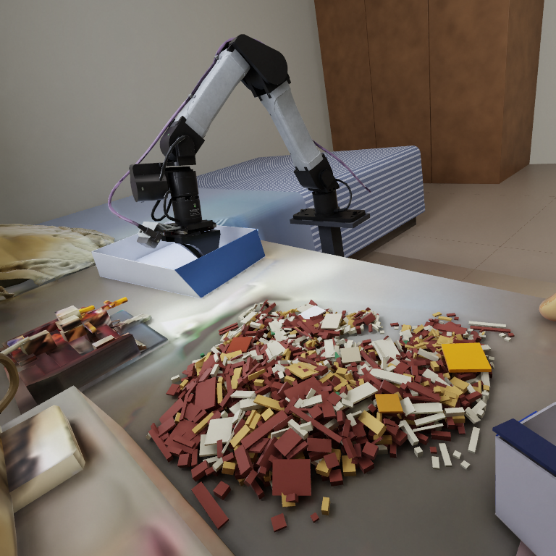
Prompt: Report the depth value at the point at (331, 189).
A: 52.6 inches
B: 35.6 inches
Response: B

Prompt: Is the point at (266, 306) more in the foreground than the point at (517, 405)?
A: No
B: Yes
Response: A

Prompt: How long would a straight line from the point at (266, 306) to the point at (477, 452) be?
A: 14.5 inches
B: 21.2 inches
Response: A

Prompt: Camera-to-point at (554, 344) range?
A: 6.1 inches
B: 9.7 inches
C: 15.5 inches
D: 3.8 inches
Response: C

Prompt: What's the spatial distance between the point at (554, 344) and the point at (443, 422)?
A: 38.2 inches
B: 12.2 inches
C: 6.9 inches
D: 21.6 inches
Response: C

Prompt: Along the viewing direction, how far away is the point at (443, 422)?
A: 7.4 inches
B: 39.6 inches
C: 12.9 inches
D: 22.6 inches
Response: C

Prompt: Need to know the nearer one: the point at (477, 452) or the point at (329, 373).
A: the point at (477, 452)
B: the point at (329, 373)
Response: A

